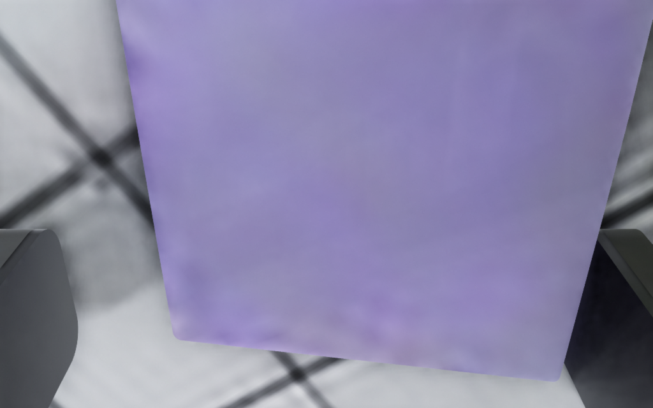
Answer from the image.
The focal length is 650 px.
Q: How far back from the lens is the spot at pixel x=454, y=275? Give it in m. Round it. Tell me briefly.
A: 0.08 metres.
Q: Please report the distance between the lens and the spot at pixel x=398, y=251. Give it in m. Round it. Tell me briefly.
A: Close to 0.08 metres.
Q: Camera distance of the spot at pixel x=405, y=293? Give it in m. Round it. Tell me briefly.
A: Close to 0.09 metres.
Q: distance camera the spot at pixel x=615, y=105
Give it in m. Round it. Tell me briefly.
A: That's 0.07 metres.
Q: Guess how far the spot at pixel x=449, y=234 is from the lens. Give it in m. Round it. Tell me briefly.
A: Looks like 0.08 metres.
